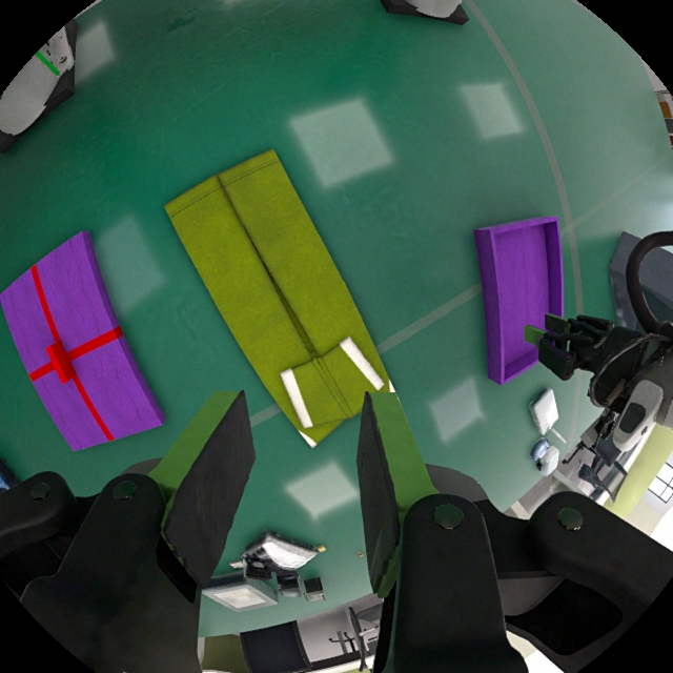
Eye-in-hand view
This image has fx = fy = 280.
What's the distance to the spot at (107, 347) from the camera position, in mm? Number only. 292
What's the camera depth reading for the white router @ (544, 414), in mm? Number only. 562
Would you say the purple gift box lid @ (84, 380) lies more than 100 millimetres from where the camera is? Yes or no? yes
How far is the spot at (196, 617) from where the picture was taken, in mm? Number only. 28
